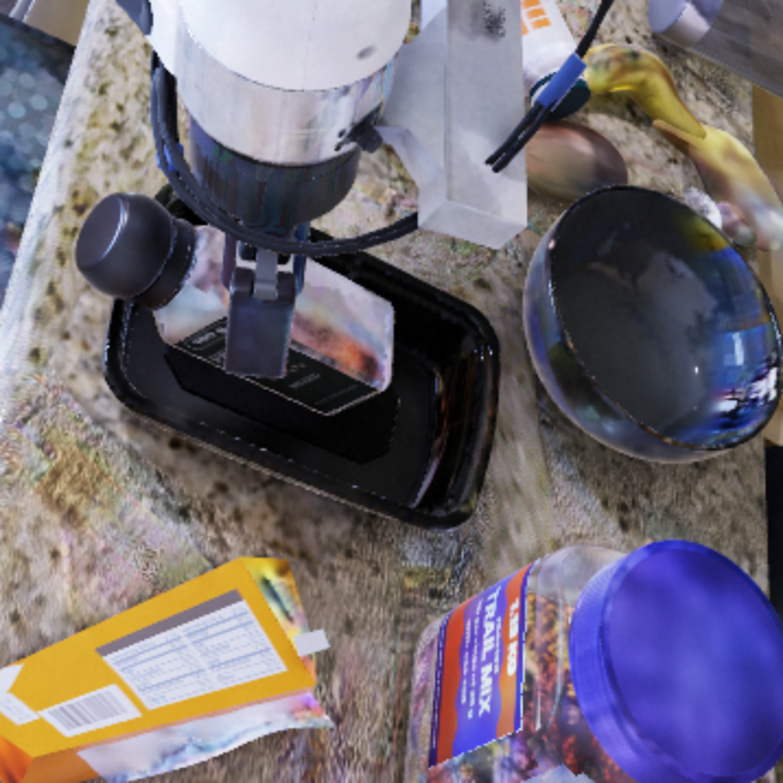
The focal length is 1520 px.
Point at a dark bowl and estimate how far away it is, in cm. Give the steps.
Pixel: (668, 320)
Endpoints: (562, 212), (737, 446)
Size in the image = √((737 - 562)² + (446 - 212)²) = 292 px
Real size ≈ 18.0 cm
Distance = focal length · real size / size in the image = 1520 · 18.0 / 292 = 93.7 cm
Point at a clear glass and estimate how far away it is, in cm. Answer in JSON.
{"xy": [711, 18], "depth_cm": 110.1}
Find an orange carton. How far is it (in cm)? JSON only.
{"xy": [114, 687], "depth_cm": 67.8}
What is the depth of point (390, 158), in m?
0.953
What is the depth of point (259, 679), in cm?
70.7
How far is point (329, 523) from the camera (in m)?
0.816
